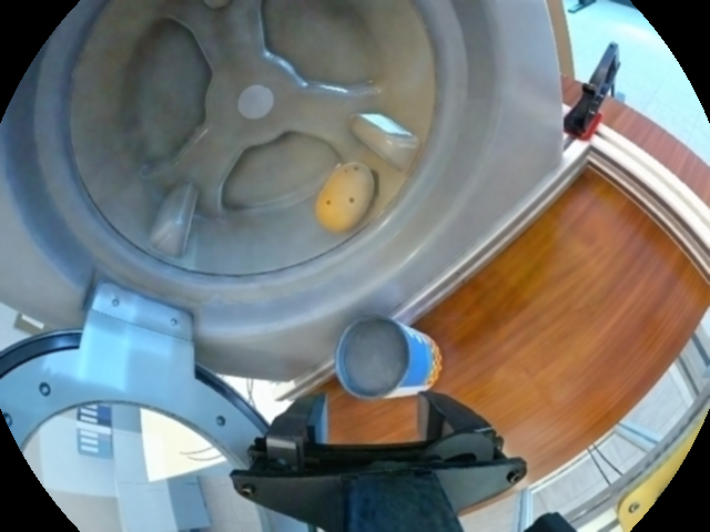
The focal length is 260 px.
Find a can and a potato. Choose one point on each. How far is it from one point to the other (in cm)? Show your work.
Can: at (361, 350), depth ~ 20.4 cm
Potato: at (354, 198), depth ~ 18.9 cm
Gap in the image plane ~ 11.7 cm
Depth gap = 20.4 - 18.9 = 1.5 cm
Total distance = sqrt(gap in the image plane**2 + depth gap**2) = sqrt(11.7**2 + 1.5**2) = 11.8 cm
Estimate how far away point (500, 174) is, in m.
0.16
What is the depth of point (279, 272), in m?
0.20
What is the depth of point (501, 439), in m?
0.08
